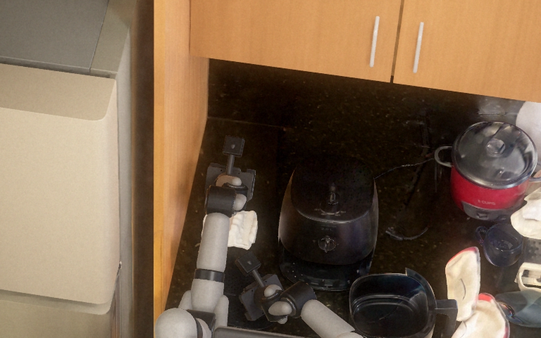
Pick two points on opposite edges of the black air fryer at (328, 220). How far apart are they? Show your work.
Actual span ≈ 32.0 cm
Endpoints: (321, 292), (336, 154)
Apparent span = √((336 − 321)² + (292 − 154)²) = 139 px
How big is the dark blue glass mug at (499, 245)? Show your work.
Actual span ≈ 10.1 cm
Endpoints: (499, 223), (499, 266)
Apparent span = 266 − 223 = 43 px
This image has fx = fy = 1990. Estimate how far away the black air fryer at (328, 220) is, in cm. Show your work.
Distance from the camera = focal length × actual span ÷ apparent span = 1990 × 32.0 ÷ 139 = 458.1 cm
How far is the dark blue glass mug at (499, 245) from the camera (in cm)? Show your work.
Distance from the camera = focal length × actual span ÷ apparent span = 1990 × 10.1 ÷ 43 = 467.4 cm
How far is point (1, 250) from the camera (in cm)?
405.3
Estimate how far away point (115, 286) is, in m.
4.21
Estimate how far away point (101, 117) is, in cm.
370.9
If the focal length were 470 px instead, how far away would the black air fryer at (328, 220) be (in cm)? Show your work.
Distance from the camera = focal length × actual span ÷ apparent span = 470 × 32.0 ÷ 139 = 108.2 cm
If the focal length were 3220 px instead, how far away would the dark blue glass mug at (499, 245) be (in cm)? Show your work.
Distance from the camera = focal length × actual span ÷ apparent span = 3220 × 10.1 ÷ 43 = 756.3 cm
